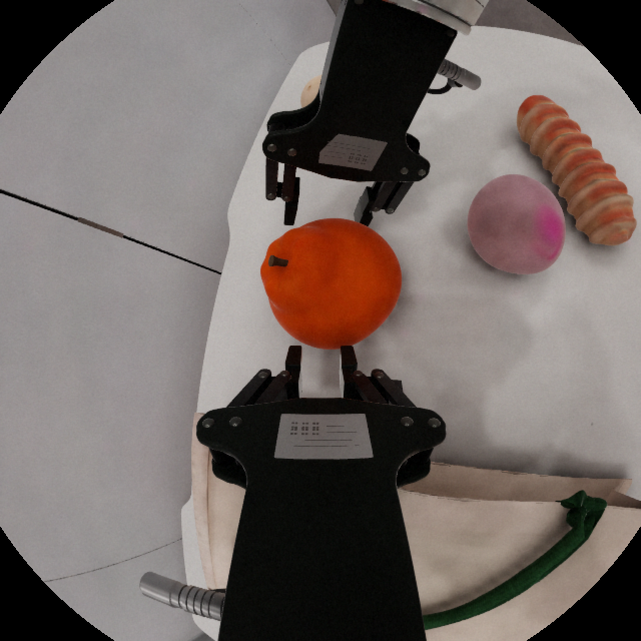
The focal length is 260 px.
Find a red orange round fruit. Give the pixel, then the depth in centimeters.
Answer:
(315, 261), 12.5 centimeters

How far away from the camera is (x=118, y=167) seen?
0.16 m

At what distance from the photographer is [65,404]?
0.474ft

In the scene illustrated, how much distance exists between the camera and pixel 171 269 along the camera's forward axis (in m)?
0.24

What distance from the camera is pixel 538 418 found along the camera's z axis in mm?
126

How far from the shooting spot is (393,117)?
0.09m

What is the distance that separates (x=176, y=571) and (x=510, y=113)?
0.75 metres

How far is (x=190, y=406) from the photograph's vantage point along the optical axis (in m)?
0.28

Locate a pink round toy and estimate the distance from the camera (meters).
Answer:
(511,224), 0.105 meters

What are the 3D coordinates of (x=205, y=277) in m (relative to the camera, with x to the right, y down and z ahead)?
(-0.131, -0.049, 0.279)

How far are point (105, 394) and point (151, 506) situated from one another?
0.560 ft

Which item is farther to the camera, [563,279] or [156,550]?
[156,550]

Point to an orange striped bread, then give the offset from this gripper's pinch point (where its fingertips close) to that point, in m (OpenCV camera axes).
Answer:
[566,161], offset (0.179, -0.138, -0.043)

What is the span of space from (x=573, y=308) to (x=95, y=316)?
37.7 centimetres

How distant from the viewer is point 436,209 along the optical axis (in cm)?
17.9

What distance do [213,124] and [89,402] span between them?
0.32 metres

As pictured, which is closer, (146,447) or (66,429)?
(66,429)

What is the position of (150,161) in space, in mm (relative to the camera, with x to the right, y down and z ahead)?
(-163, -153, 183)

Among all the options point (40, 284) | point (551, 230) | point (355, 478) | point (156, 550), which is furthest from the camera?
point (156, 550)

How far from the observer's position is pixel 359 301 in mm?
134
